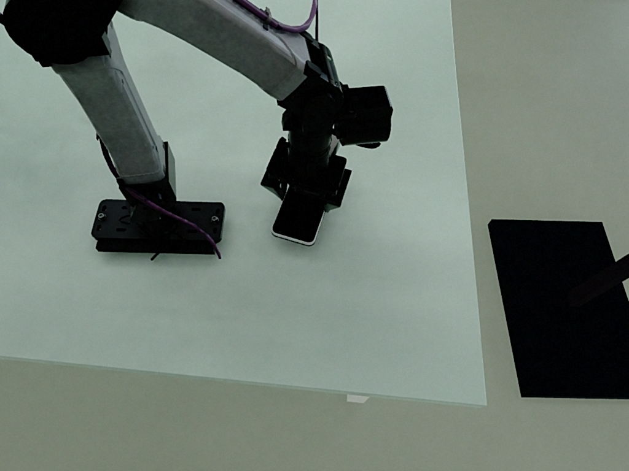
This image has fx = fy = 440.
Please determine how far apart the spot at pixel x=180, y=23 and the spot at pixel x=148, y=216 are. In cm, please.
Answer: Around 29.6 cm
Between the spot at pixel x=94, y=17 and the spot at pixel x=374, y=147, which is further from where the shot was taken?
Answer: The spot at pixel x=374, y=147
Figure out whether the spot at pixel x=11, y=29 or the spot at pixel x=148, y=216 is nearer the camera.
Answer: The spot at pixel x=11, y=29
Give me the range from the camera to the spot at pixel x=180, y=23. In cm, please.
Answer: Around 37.8 cm
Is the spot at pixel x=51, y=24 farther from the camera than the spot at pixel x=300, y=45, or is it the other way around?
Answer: The spot at pixel x=300, y=45
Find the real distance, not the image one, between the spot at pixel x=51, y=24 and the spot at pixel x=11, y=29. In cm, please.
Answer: Around 2.9 cm
